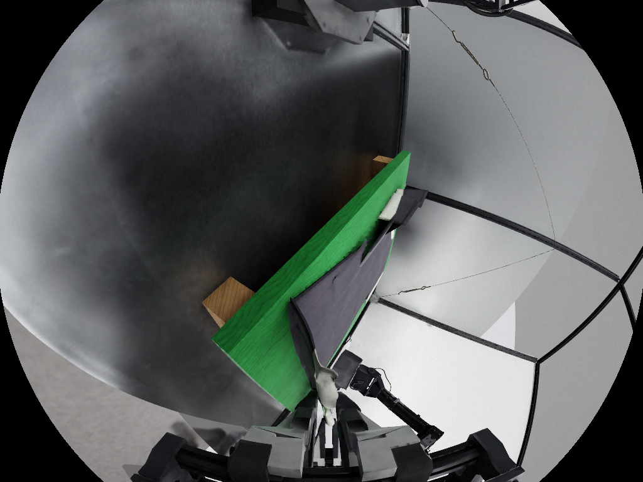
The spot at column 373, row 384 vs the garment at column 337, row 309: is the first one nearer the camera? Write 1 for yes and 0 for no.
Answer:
0
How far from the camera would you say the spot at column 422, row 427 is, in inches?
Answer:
Approx. 18 in
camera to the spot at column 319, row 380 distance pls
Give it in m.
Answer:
Approx. 0.12 m
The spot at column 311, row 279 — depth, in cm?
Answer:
Approx. 21 cm
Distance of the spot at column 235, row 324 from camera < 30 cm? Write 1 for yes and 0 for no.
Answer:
1
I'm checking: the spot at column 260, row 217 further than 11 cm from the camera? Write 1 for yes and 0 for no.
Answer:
1
